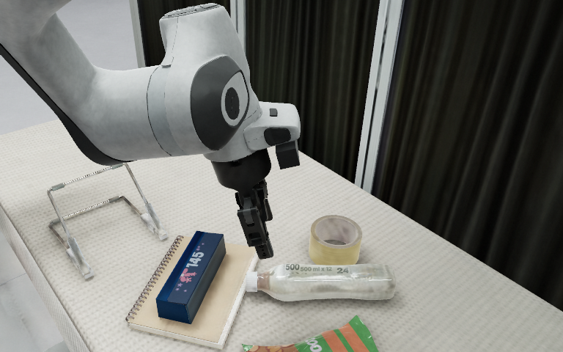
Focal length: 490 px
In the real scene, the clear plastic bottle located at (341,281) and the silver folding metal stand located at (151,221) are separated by 0.375 m, point to point.
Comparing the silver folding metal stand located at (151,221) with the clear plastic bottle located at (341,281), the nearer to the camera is the clear plastic bottle.
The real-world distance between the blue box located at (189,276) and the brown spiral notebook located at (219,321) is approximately 0.082 m.
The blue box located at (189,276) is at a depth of 0.743 m.
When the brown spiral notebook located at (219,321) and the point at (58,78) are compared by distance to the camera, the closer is the point at (58,78).
